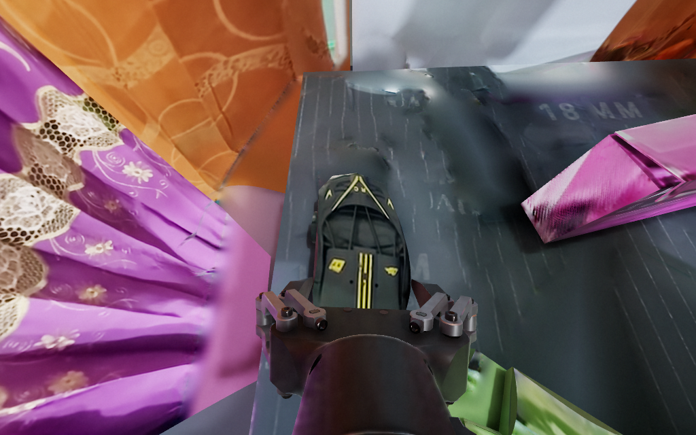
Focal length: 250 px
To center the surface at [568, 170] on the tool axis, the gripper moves one hundred eighty-nine millimetres to the right and one hundred one millimetres up.
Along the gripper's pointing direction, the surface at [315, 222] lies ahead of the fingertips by twenty millimetres.
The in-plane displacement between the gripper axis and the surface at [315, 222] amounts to forty-seven millimetres to the left and fifty-two millimetres up.
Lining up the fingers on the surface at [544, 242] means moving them two hundred one millimetres to the right and twenty-eight millimetres up.
